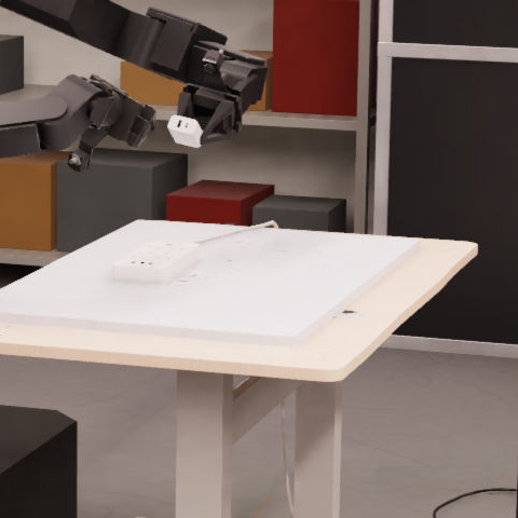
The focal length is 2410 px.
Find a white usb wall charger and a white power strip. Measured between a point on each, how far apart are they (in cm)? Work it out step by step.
White usb wall charger: at (181, 133), depth ≈ 387.9 cm
White power strip: at (174, 256), depth ≈ 380.7 cm
Offset across the image ≈ 19.9 cm
Depth offset = 387.9 − 380.7 = 7.2 cm
Total distance = √(offset across the image² + depth offset²) = √(19.9² + 7.2²) = 21.2 cm
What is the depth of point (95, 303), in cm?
357.3
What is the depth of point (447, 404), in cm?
550.0
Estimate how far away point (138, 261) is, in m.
3.760
